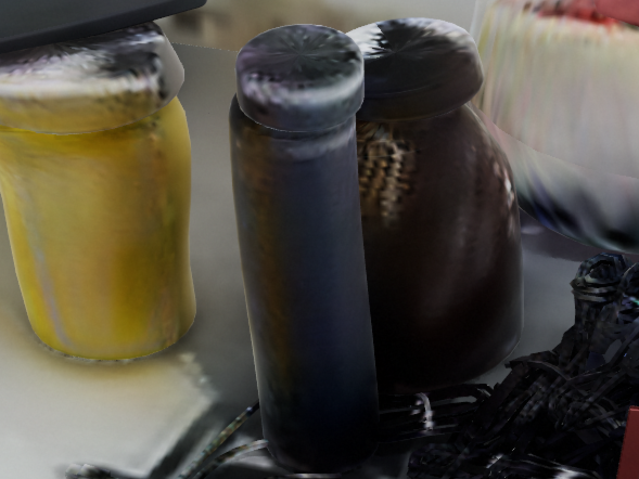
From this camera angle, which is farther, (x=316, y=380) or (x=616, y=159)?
(x=616, y=159)

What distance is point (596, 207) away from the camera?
115.3 cm

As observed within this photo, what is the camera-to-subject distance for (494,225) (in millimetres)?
1079

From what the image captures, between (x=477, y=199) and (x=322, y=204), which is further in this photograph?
(x=477, y=199)

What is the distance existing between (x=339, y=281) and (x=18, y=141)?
177 millimetres

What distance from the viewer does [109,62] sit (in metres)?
1.051

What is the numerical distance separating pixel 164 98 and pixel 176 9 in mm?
55

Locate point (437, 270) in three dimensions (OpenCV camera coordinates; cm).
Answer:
(5.9, 1.5, 106.7)

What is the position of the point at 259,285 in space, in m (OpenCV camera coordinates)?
(-0.028, 0.022, 1.013)

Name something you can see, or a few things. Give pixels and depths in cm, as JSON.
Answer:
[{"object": "yellow bottle", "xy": [100, 198], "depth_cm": 108.2}, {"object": "dark thermos", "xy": [308, 312], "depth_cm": 101.1}]

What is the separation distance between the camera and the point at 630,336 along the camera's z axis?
1018 mm

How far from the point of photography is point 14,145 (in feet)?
3.474

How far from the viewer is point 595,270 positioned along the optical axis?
107.7 centimetres

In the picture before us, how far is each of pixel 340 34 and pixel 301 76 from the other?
39mm

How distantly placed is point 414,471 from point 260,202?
0.162 m

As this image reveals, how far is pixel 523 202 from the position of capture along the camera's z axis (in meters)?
1.196

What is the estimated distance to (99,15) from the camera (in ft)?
3.520

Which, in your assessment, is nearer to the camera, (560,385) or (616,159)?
(560,385)
